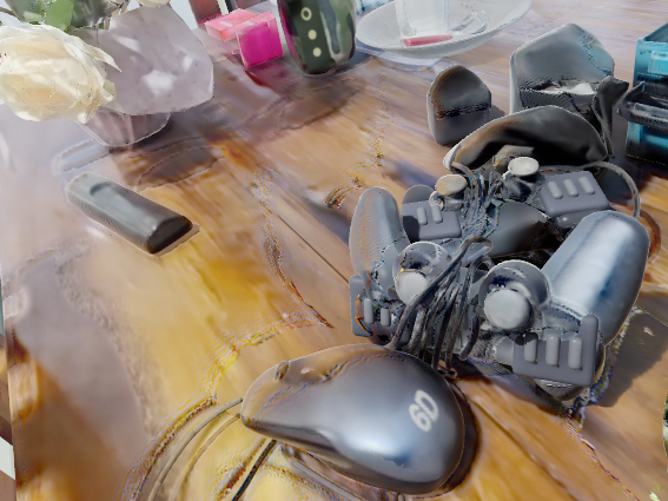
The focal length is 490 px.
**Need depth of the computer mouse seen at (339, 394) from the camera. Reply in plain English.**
The camera is 23.7 cm from the computer mouse seen at (339, 394).

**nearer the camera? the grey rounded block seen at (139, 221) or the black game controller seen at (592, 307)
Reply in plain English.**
The black game controller, it seems.

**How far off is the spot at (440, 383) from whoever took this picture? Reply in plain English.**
The depth is 24.5 cm.

